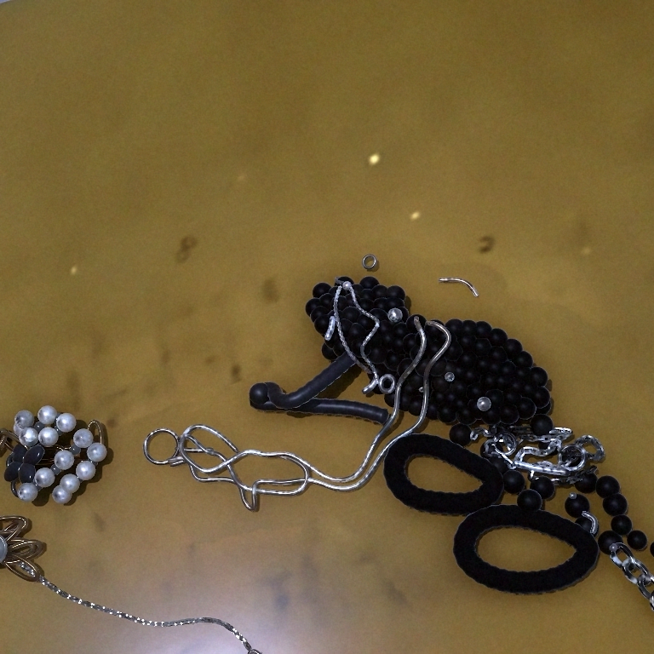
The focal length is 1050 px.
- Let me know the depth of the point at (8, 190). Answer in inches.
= 13.9
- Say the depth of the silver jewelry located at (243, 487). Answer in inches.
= 12.0
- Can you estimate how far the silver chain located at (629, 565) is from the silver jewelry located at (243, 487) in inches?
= 4.4
